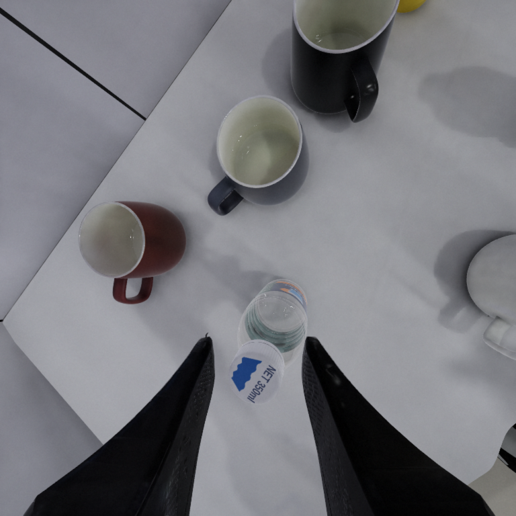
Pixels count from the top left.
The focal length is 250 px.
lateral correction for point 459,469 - Right: 23.3 cm
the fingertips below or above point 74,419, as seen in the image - Above
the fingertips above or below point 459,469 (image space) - Above
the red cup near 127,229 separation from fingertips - 28.9 cm
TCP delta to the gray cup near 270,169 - Right: 1.4 cm / up: 6.8 cm / forward: 20.3 cm
